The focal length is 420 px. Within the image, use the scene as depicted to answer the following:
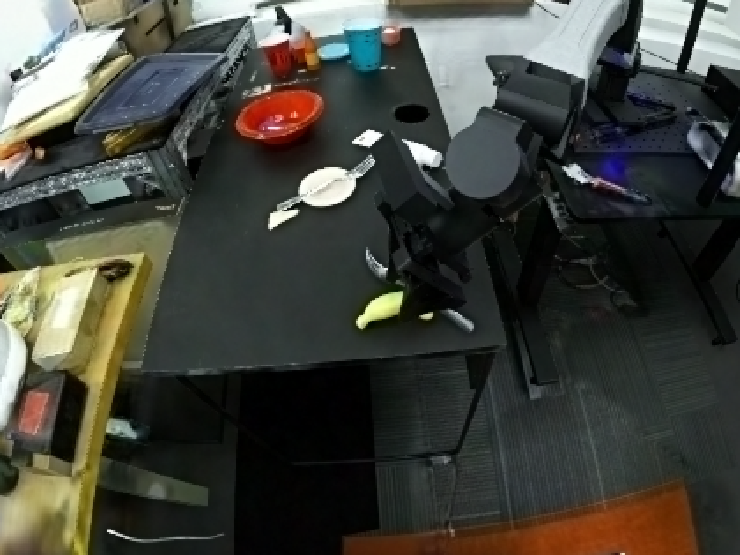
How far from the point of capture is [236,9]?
1.425m

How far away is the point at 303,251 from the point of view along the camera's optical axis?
61.9 centimetres

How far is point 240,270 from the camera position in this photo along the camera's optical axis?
611 millimetres

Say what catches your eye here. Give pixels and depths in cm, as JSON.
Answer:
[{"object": "black box", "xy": [51, 407], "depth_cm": 42.3}, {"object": "blue cup", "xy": [362, 39], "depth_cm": 86.7}, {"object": "red bowl", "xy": [258, 113], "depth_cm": 82.3}, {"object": "dark plastic lid", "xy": [134, 94], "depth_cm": 80.6}]

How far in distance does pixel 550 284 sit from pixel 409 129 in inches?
35.22

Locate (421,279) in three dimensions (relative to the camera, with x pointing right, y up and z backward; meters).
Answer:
(0.046, -0.001, -0.371)

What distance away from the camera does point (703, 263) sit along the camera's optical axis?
1.202 metres

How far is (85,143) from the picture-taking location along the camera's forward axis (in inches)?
31.50

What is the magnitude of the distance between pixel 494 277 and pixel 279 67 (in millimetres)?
978

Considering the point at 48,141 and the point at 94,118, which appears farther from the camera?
the point at 48,141

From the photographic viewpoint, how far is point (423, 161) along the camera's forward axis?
0.688 m

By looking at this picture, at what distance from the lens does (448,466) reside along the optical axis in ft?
3.555

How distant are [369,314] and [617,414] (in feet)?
3.354

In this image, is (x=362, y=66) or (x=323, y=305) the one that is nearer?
(x=323, y=305)

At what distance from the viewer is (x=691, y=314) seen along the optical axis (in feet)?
4.113

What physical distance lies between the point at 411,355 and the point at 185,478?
1.023 m

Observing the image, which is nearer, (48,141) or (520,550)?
(48,141)

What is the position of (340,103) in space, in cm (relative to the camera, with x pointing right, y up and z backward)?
(-6.6, 37.9, -86.6)
